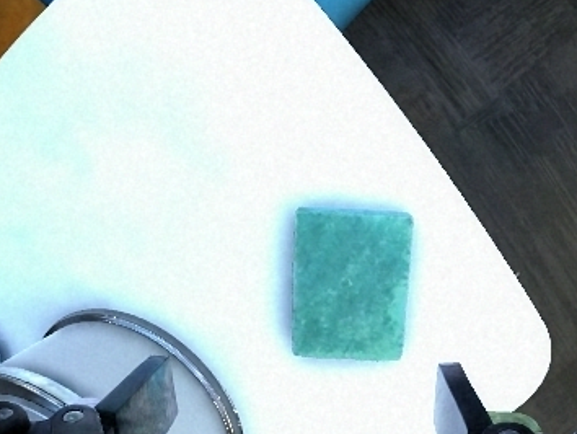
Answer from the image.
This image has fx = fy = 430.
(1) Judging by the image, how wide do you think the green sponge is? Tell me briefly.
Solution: Close to 6.0cm.
